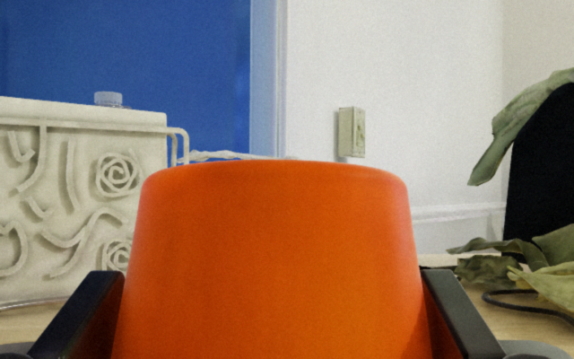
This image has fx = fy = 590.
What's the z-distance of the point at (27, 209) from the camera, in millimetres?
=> 482
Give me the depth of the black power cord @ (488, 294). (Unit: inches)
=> 20.5
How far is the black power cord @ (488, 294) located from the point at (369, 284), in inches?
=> 17.9
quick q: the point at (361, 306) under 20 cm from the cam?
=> Yes
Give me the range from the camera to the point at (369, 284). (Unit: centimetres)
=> 10.2
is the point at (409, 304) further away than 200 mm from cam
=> No
